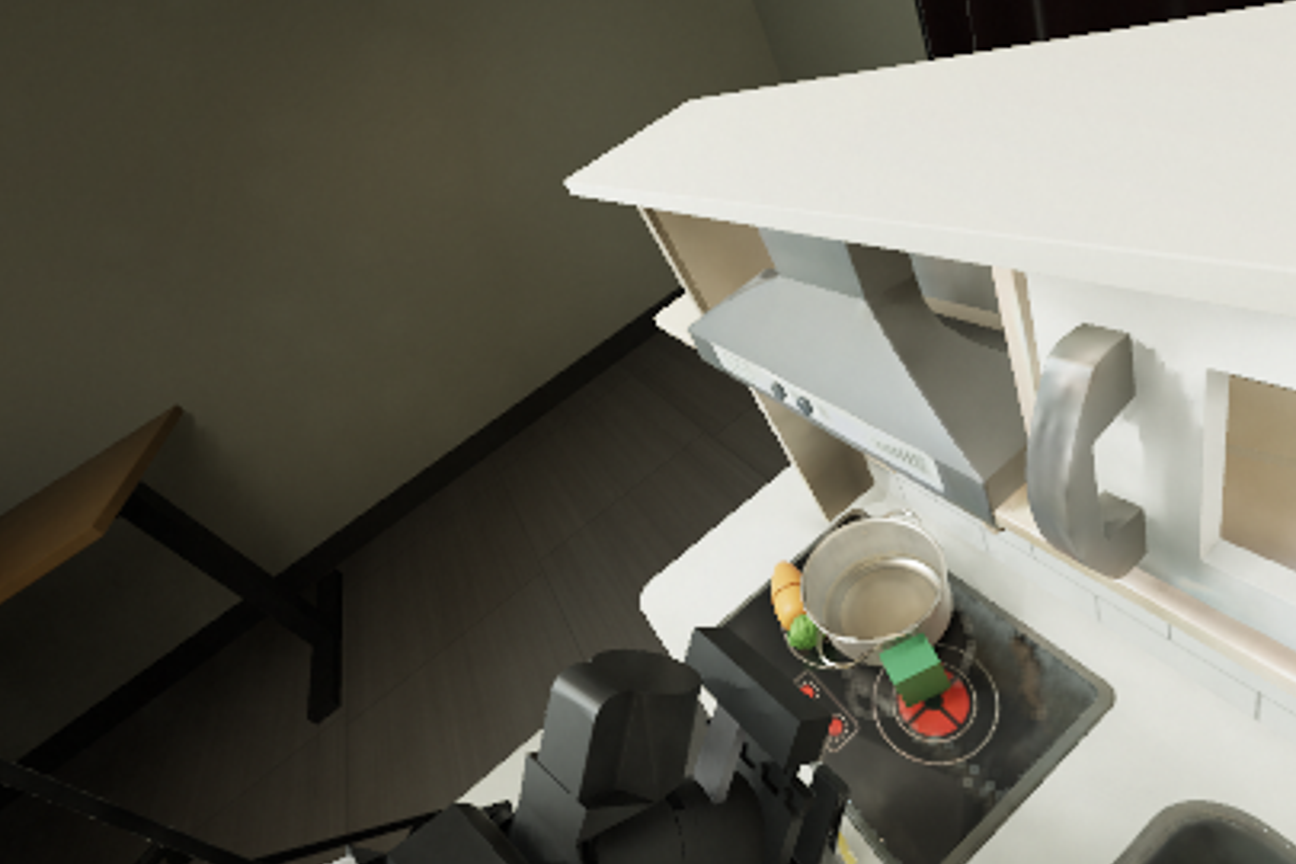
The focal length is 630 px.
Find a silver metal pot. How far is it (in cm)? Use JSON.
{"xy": [878, 571], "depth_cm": 57.6}
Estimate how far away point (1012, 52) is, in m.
0.259
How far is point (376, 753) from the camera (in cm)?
147.2
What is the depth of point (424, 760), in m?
1.394
